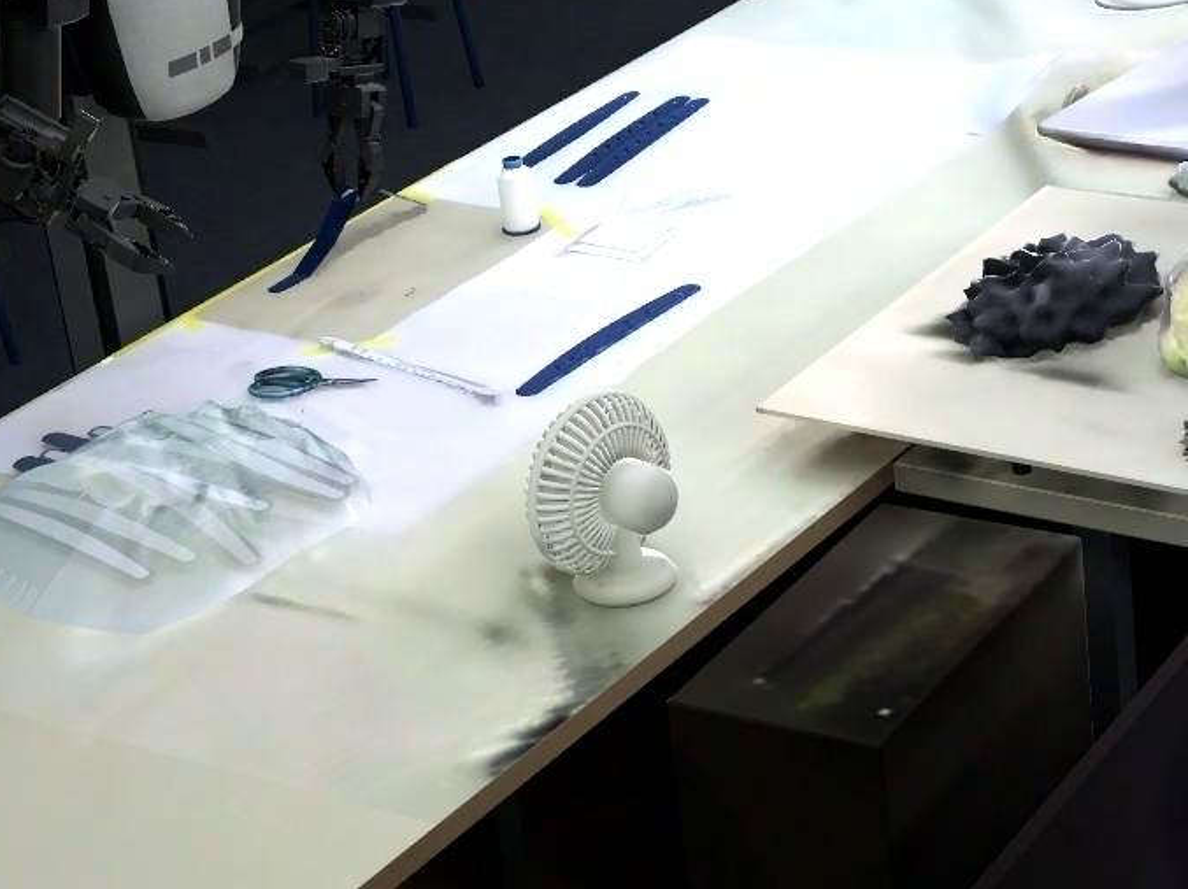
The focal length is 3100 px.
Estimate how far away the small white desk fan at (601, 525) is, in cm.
351.8
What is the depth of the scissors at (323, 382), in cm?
434.0
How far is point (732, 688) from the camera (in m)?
3.367
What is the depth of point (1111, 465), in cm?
348.4
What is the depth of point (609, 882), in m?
3.971
